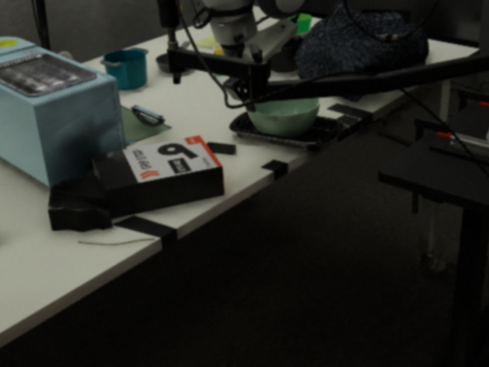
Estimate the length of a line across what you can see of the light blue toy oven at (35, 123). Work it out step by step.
Real size: about 24.9 cm
Edges: (15, 165), (67, 58)
Apparent size = sqrt((67 - 15)^2 + (165 - 58)^2) = 119 px
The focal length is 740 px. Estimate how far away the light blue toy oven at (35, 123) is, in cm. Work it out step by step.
Distance = focal length * real size / apparent size = 740 * 24.9 / 119 = 154.8 cm
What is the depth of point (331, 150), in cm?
336.6
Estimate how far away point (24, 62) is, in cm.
156.6
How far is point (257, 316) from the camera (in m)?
2.32
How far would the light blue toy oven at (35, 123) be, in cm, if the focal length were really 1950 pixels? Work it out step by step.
Distance = focal length * real size / apparent size = 1950 * 24.9 / 119 = 408.0 cm
